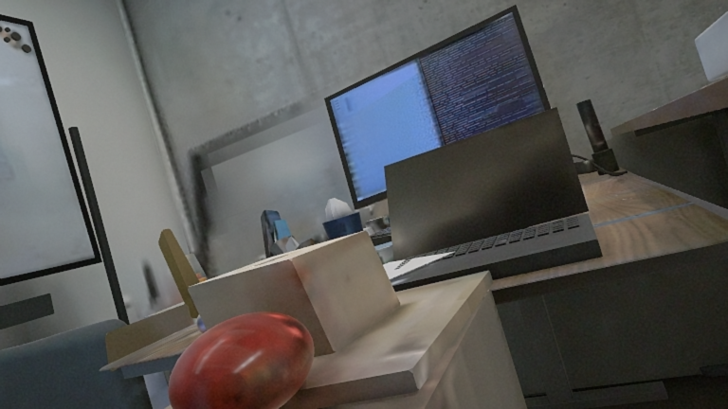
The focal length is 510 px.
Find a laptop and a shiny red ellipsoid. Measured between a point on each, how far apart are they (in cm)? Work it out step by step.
Laptop: at (479, 193), depth ≈ 70.6 cm
Shiny red ellipsoid: at (272, 361), depth ≈ 25.3 cm
Gap in the image plane ≈ 22.5 cm
Depth gap = 70.6 − 25.3 = 45.3 cm
Total distance = √(gap in the image plane² + depth gap²) = √(22.5² + 45.3²) = 50.6 cm
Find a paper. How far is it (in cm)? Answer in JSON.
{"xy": [419, 261], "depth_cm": 61.8}
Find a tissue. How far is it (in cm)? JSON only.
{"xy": [343, 208], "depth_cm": 94.6}
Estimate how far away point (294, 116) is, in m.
2.21
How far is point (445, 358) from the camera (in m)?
0.30
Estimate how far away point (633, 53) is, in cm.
166.9
